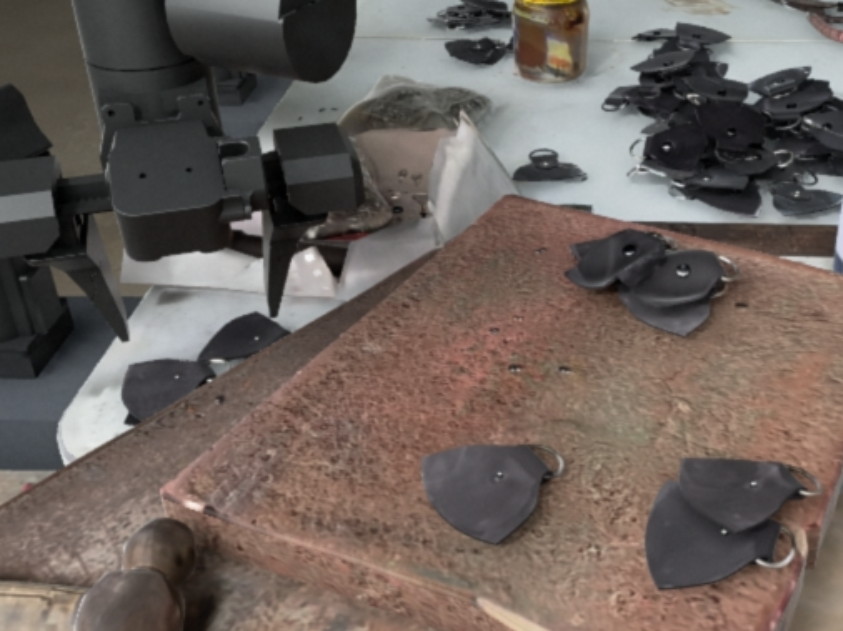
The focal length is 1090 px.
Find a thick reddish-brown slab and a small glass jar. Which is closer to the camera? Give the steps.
Thick reddish-brown slab: at (515, 367), depth ≈ 56.2 cm
Small glass jar: at (547, 50), depth ≈ 106.4 cm
Comparison: 56.2 < 106.4
Closer to the camera: thick reddish-brown slab
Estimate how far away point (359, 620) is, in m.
0.456
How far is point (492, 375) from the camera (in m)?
0.556
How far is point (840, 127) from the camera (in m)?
0.904
